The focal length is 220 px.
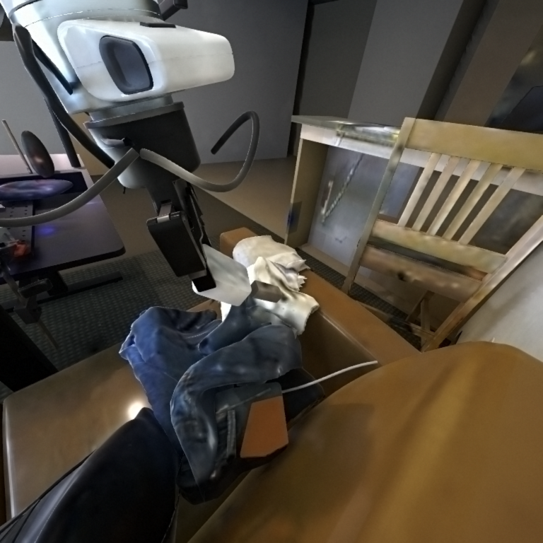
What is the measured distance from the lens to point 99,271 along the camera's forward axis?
1513mm

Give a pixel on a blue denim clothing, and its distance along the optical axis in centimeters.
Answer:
(186, 364), 42.7 centimeters

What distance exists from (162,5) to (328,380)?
3.281 ft

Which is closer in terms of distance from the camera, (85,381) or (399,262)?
(85,381)

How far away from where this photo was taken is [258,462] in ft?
0.85

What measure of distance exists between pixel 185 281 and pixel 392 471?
1.51 metres

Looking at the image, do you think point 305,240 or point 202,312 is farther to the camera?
point 305,240

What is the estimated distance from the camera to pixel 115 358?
590 mm

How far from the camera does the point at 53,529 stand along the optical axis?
0.14 metres

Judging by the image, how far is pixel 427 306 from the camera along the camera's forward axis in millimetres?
1203

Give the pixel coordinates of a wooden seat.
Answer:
[464, 271]

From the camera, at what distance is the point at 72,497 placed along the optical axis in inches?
6.16

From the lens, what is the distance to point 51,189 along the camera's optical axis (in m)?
0.63

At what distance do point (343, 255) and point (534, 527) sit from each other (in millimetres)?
1762

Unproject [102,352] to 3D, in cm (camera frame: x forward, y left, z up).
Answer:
(60.7, 45.9, -22.0)

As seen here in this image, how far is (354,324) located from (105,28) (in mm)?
489

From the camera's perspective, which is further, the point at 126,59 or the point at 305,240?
the point at 305,240

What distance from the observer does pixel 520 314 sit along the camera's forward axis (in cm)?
66.8

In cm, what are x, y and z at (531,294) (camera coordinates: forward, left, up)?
(70.0, -81.2, -7.2)
